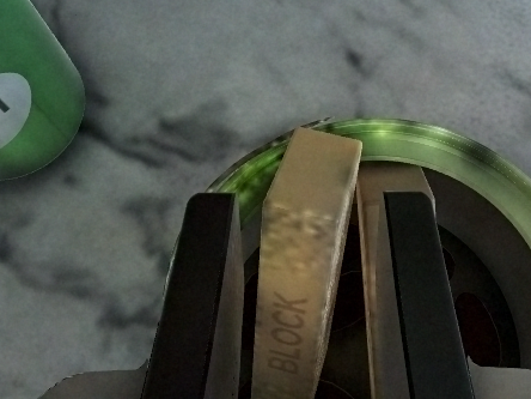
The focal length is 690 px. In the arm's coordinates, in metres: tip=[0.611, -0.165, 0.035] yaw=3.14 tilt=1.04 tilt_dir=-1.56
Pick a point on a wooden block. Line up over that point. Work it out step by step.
Wooden block: pixel (286, 344)
Where the gripper would land: (313, 283)
Gap right in the picture ≈ -0.006 m
Gap up in the picture ≈ -0.010 m
Picture right, in the arm's axes = (cos(yaw), sin(yaw)) = (cos(3.14), sin(3.14)) = (-1.000, 0.002)
Picture up, in the arm's axes = (-sin(yaw), cos(yaw)) = (-0.002, -1.000)
Move = gap right × picture right + gap up × picture up = -0.006 × (-1.000, 0.002) + (-0.010) × (-0.002, -1.000) = (0.006, 0.010) m
New position = tip + move = (0.611, -0.165) + (0.006, 0.010) = (0.617, -0.155) m
Distance to move = √(0.006² + 0.010²) = 0.012 m
Lined up already (within 0.02 m)? 0.012 < 0.02, so yes
